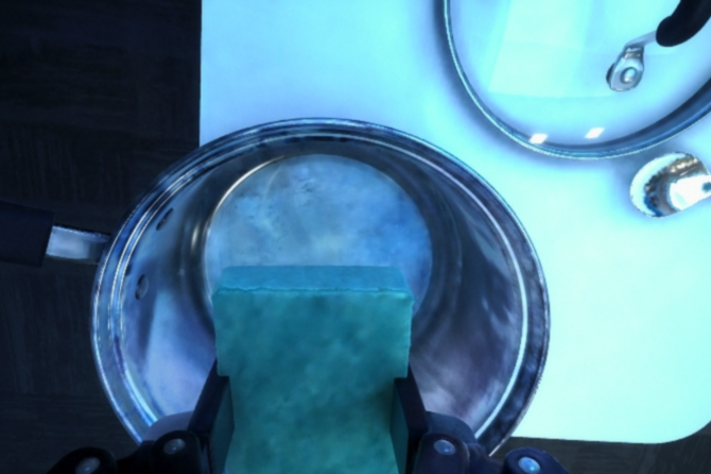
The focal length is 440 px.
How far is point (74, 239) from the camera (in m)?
0.165
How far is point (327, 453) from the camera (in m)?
0.150
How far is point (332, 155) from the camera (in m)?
0.238
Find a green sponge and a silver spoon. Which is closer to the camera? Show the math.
Green sponge: at (297, 392), depth ≈ 14.1 cm
Silver spoon: at (686, 188), depth ≈ 24.8 cm
Depths: 14.1 < 24.8
Answer: green sponge
